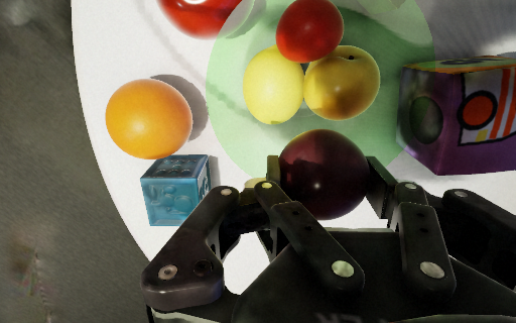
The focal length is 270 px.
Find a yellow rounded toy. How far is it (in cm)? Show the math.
Pixel: (279, 98)
Opposite edges: (246, 66), (299, 107)
Span in the image = √((299 - 246)² + (107 - 66)²) = 67 px
Actual span ≈ 5.4 cm
Depth = focal length · actual span / span in the image = 270 · 5.4 / 67 = 21.8 cm
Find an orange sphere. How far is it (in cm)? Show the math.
Pixel: (151, 107)
Opposite edges: (148, 78), (148, 159)
Span in the image = 159 - 78 = 81 px
Actual span ≈ 6.6 cm
Depth = focal length · actual span / span in the image = 270 · 6.6 / 81 = 22.0 cm
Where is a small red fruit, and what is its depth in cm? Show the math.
Pixel: (316, 39)
Opposite edges: (276, 31), (343, 31)
Span in the image = 343 - 276 = 67 px
Actual span ≈ 4.6 cm
Depth = focal length · actual span / span in the image = 270 · 4.6 / 67 = 18.5 cm
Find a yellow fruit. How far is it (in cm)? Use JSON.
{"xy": [333, 76], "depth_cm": 19.6}
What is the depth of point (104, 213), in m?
1.640
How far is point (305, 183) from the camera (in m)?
0.140
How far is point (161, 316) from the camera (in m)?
0.077
